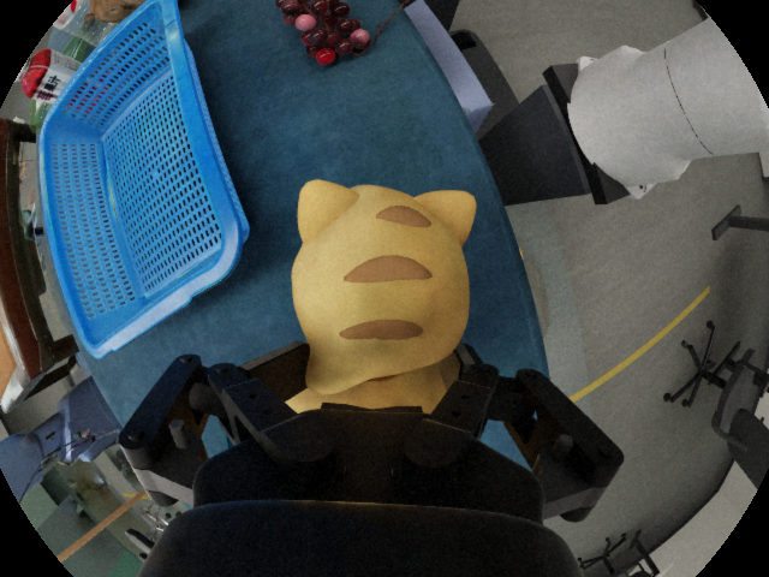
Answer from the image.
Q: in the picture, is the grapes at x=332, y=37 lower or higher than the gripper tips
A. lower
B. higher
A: B
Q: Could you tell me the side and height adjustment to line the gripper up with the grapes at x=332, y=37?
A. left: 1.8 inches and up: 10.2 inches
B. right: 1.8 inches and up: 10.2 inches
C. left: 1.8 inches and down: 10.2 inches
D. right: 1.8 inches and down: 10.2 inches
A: A
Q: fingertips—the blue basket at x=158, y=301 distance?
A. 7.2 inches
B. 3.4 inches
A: A
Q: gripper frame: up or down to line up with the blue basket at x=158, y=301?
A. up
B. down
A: A
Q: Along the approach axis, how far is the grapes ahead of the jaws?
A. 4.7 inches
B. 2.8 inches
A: A
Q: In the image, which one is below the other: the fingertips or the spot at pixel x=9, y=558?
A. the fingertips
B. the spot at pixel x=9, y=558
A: B
